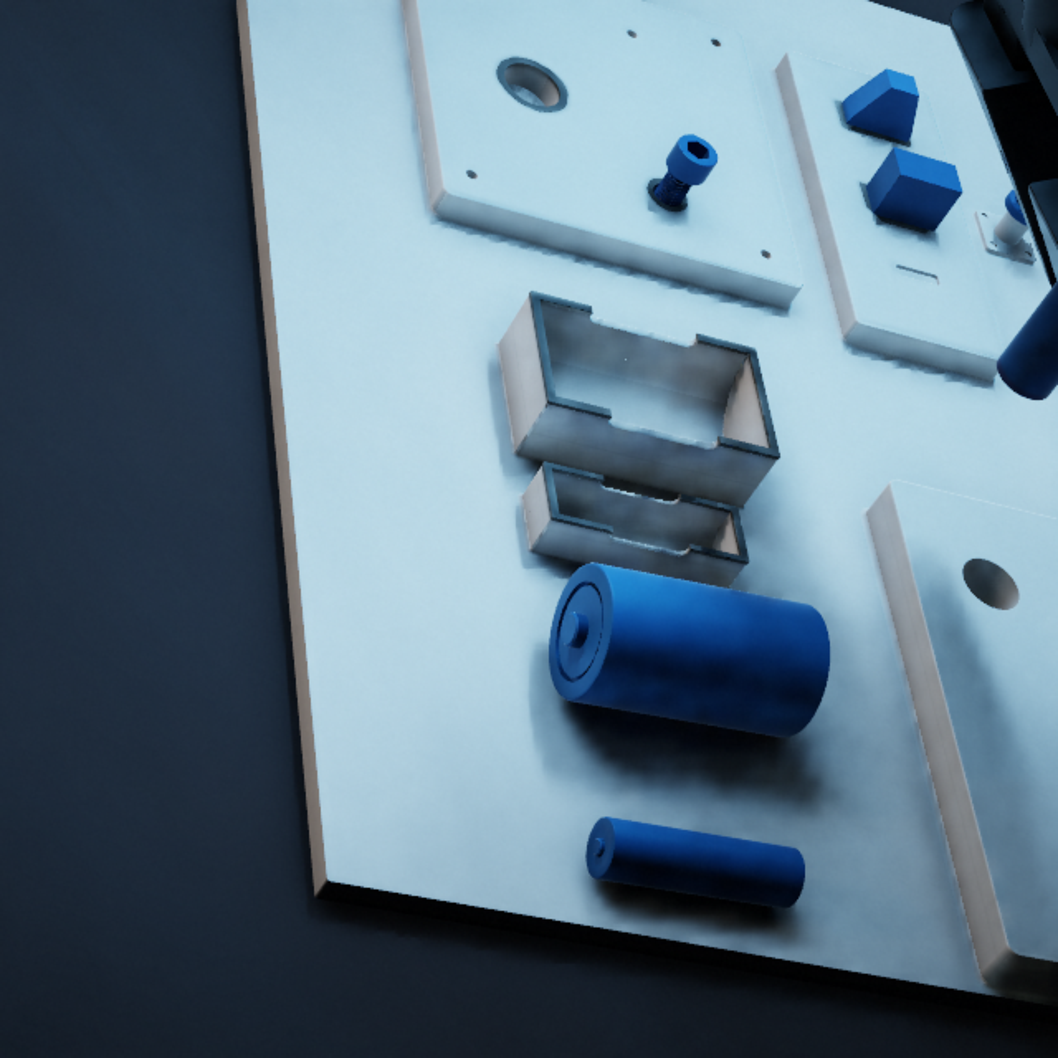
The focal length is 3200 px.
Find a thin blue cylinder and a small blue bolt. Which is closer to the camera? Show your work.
Thin blue cylinder: pixel (635, 865), depth ≈ 71.0 cm
Small blue bolt: pixel (693, 151), depth ≈ 87.8 cm
Comparison: 71.0 < 87.8
Answer: thin blue cylinder
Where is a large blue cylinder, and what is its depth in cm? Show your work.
Pixel: (771, 683)
Endpoints: (552, 626), (827, 676)
Apparent span = sqrt((827 - 552)^2 + (676 - 626)^2) = 280 px
Physical span ≈ 6.6 cm
Depth = focal length * physical span / apparent span = 3200 * 6.6 / 280 = 75.4 cm
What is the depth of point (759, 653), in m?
0.745
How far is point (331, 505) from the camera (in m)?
0.758
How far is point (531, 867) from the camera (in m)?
0.711
